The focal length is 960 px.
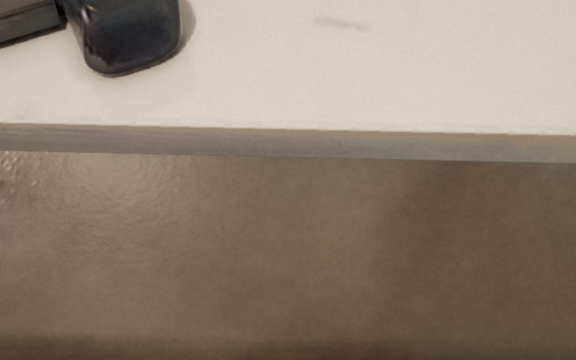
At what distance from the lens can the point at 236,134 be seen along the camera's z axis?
37.8 cm

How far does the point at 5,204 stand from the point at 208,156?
26.8 cm

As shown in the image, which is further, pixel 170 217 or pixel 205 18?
pixel 170 217

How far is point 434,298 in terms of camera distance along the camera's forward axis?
1.17 m

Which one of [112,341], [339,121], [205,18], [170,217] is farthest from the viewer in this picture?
[170,217]

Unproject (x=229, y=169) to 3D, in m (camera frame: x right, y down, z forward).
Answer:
(-0.077, -0.014, 1.265)

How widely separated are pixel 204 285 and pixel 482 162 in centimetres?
40.7

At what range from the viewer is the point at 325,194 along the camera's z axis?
4.092ft

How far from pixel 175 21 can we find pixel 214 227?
0.84m

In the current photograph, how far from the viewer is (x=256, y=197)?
4.076ft

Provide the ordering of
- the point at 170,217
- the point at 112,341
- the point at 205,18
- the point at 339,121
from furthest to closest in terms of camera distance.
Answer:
the point at 170,217
the point at 112,341
the point at 205,18
the point at 339,121

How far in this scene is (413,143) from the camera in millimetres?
381

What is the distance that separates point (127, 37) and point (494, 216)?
92.6cm

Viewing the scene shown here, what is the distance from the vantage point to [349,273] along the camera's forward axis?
118.6 centimetres

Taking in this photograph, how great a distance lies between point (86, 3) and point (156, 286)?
831 millimetres

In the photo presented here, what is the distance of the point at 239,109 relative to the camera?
378mm

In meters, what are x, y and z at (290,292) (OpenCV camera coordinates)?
(0.003, 0.137, 1.171)

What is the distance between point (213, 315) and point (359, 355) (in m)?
0.18

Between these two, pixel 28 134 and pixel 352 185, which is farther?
pixel 352 185

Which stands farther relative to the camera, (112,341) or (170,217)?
(170,217)

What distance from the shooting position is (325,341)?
1137 millimetres

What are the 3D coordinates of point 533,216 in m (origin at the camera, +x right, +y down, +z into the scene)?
(0.315, 0.047, 1.235)

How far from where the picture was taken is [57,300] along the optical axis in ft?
3.80
